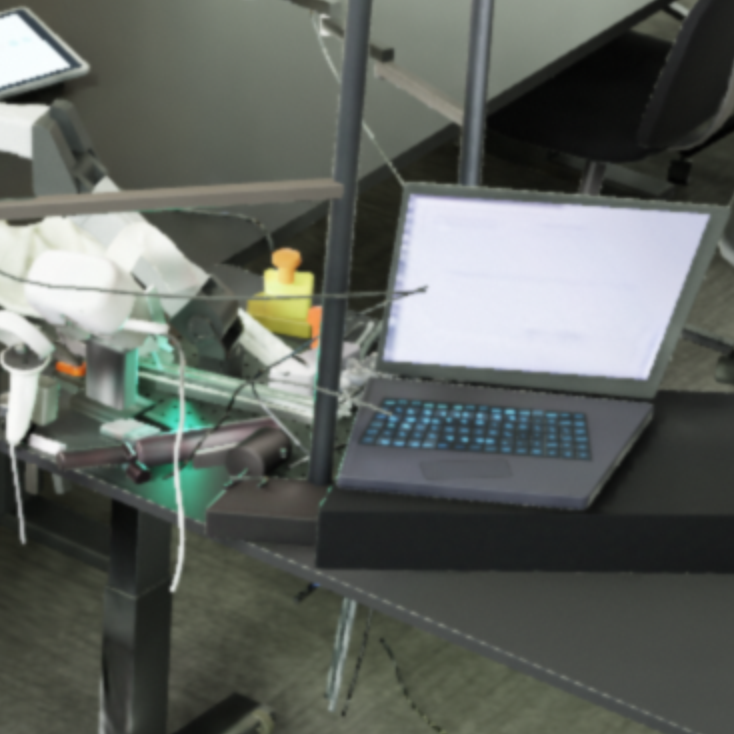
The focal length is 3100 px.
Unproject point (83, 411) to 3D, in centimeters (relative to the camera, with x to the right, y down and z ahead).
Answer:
(-37.6, 5.8, 410.0)

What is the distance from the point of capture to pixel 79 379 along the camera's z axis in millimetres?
4160

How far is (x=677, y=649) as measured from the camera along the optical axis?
3.709 m

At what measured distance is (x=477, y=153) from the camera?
4.163 m

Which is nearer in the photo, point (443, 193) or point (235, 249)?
point (443, 193)

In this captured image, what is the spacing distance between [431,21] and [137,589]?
4.845 ft

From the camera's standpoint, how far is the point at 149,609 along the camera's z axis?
4435mm

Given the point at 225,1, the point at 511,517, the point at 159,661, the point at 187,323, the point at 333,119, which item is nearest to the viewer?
the point at 511,517

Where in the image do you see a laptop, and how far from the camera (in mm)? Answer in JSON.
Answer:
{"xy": [623, 303], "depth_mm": 3974}

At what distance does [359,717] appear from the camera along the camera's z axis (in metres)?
4.880

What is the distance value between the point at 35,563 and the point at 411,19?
3.831ft

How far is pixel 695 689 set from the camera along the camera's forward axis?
3638 mm

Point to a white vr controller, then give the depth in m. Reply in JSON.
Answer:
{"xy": [23, 347], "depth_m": 3.992}

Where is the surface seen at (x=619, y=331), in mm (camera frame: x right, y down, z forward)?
(323, -46, 3986)

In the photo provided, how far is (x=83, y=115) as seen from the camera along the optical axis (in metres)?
5.026

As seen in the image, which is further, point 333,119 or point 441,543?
point 333,119

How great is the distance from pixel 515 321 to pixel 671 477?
0.291m

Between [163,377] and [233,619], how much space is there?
1.031 m

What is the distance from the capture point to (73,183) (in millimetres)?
4075
